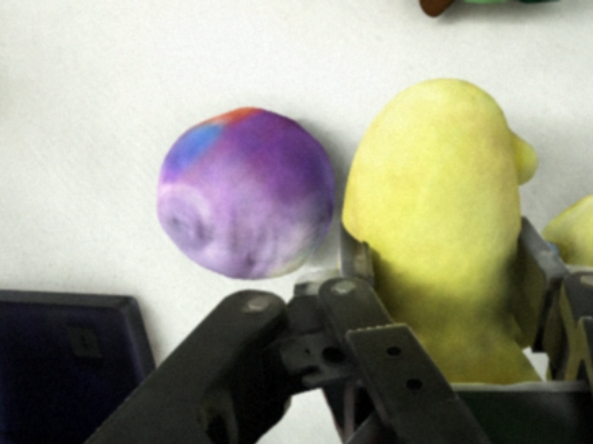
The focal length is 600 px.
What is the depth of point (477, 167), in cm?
14.4
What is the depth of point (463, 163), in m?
0.143
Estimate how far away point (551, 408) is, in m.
0.098
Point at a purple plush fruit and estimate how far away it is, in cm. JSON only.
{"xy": [238, 183], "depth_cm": 20.2}
